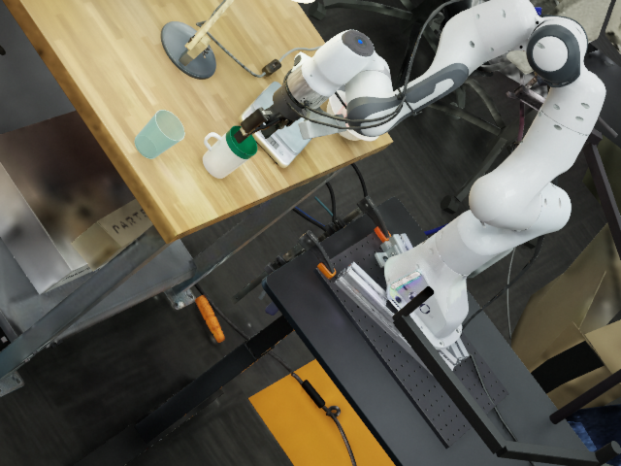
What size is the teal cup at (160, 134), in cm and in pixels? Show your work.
Actual span ≈ 10.5 cm
Edges: (141, 154), (177, 118)
Apparent span = √((177 - 141)² + (154 - 118)²) = 51 px
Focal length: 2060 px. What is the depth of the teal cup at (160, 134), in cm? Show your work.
Distance from the camera = focal length × actual span / apparent span = 2060 × 10.5 / 51 = 424.1 cm
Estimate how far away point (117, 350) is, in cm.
495.0
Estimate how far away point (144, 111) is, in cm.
428.9
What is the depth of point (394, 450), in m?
4.119
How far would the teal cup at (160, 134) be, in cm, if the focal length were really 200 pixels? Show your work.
Distance from the camera = focal length × actual span / apparent span = 200 × 10.5 / 51 = 41.2 cm
